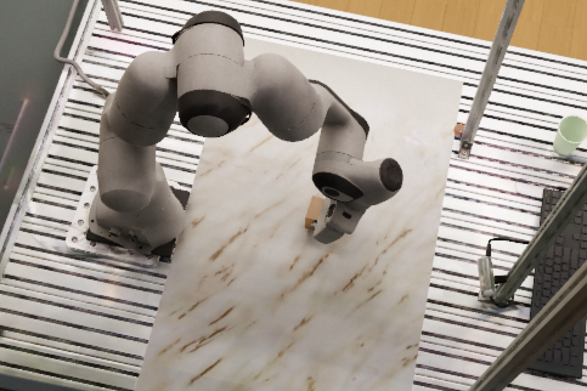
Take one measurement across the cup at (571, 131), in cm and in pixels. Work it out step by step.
Physical size ≈ 10.1 cm
Endpoints: (554, 149), (584, 119)
Apparent size = sqrt((584 - 554)^2 + (149 - 119)^2) = 42 px
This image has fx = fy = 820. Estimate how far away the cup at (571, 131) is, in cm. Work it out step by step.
Distance from the camera = focal length * physical size / apparent size = 820 * 10.1 / 42 = 197.2 cm
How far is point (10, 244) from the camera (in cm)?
192.6
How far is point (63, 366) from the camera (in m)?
1.84
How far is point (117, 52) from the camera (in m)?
2.11
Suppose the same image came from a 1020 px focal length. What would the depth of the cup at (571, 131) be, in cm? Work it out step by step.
Distance from the camera = focal length * physical size / apparent size = 1020 * 10.1 / 42 = 245.3 cm
